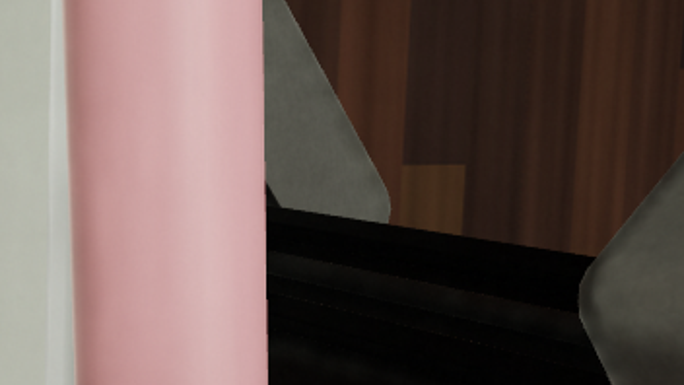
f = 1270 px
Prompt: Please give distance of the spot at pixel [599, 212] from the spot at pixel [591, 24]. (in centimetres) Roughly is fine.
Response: About 23cm.

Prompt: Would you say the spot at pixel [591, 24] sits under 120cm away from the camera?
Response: No.

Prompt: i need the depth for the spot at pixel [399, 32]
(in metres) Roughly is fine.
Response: About 1.34m.

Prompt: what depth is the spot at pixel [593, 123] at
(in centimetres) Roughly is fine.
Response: About 156cm.

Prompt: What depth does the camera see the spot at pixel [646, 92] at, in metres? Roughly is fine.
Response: About 1.63m.

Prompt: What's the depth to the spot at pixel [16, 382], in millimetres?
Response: About 315mm.

